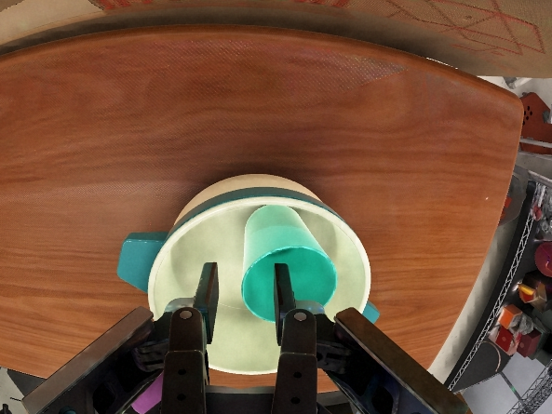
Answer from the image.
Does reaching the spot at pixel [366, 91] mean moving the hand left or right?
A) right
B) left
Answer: A
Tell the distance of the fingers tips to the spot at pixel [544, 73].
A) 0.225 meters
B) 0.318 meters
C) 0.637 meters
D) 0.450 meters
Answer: B
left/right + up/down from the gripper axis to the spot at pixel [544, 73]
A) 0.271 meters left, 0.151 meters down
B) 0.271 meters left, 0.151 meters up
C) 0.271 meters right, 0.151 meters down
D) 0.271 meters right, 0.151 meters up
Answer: D
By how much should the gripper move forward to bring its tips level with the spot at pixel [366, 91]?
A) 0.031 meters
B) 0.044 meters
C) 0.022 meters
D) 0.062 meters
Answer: D
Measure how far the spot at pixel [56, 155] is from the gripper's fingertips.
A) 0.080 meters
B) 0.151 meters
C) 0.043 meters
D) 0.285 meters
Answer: B
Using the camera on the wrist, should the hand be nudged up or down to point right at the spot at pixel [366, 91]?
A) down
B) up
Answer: B
